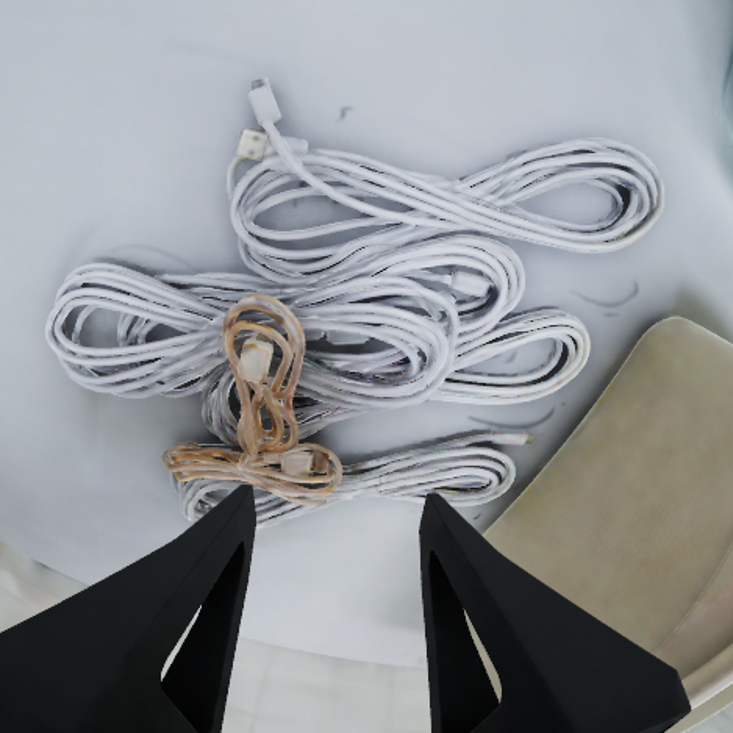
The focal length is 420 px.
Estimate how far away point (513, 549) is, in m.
0.211
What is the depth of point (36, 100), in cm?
13.7
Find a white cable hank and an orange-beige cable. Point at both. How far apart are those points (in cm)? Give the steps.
White cable hank: at (583, 341), depth ≈ 17.1 cm
Orange-beige cable: at (249, 432), depth ≈ 17.9 cm
Offset across the image ≈ 15.8 cm
Depth offset = 17.9 - 17.1 = 0.8 cm
Total distance = sqrt(offset across the image^2 + depth offset^2) = sqrt(15.8^2 + 0.8^2) = 15.8 cm
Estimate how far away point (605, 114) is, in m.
0.134
